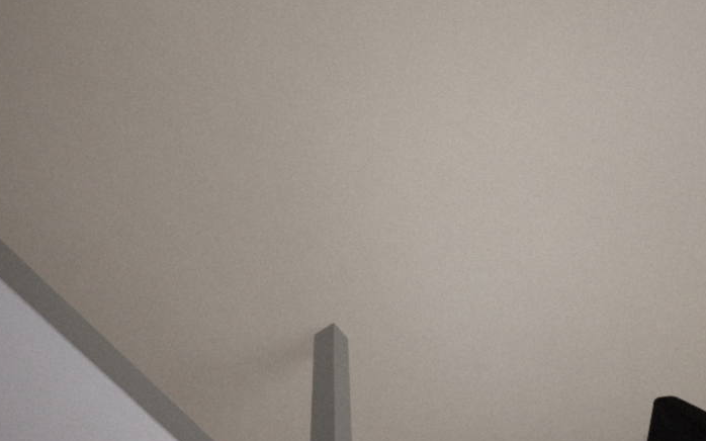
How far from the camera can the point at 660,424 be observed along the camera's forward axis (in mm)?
105

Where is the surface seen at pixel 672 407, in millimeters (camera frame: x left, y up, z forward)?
(-46, -27, 101)

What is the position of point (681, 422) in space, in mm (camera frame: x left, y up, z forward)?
(-46, -28, 98)

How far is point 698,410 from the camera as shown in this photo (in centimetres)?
9.9

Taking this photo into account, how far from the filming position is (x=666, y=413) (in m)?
0.103

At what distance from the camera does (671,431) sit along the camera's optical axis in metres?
0.101

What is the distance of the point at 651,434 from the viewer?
10.8 cm

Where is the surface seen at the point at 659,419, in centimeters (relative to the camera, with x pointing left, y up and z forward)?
(-4.6, -3.0, 10.5)

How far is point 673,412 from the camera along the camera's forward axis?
0.100m

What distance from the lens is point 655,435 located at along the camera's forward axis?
0.350 feet

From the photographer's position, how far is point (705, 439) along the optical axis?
9.1cm

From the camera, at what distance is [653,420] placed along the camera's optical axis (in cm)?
10.7
